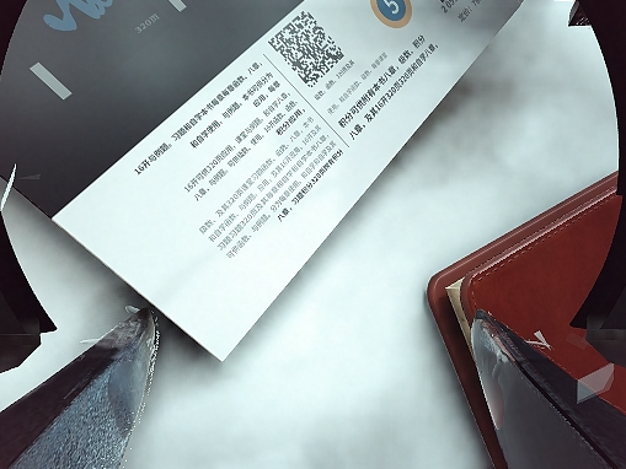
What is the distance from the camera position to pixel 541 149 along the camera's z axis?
0.192 meters

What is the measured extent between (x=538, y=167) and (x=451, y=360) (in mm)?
97

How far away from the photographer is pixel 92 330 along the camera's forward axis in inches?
4.61

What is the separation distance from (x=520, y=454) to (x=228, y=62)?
0.387ft

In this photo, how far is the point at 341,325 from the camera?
14.6 centimetres

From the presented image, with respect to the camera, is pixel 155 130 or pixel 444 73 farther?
pixel 444 73

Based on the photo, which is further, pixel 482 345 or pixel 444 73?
pixel 444 73

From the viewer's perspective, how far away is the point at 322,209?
4.72 inches

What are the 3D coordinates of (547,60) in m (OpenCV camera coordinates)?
(0.111, -0.082, 0.200)

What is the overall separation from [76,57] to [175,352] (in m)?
0.082

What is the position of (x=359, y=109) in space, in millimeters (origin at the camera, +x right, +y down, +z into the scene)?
(14, -38, 128)

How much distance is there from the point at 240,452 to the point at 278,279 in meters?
0.058

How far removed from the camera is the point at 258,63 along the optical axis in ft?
0.383

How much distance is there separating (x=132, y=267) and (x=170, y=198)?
19mm

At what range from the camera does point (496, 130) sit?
0.599 ft

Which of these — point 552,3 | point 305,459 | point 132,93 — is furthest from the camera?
point 552,3

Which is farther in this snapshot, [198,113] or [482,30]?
[482,30]

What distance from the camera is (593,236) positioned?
0.547 ft

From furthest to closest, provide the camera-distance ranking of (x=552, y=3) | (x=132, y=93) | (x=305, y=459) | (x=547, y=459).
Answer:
(x=552, y=3), (x=305, y=459), (x=132, y=93), (x=547, y=459)

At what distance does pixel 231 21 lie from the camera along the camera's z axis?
0.377ft

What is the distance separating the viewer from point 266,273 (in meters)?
0.112

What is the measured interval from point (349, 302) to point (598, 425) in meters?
0.082

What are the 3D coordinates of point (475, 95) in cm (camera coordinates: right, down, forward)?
(6.9, -5.9, 18.0)
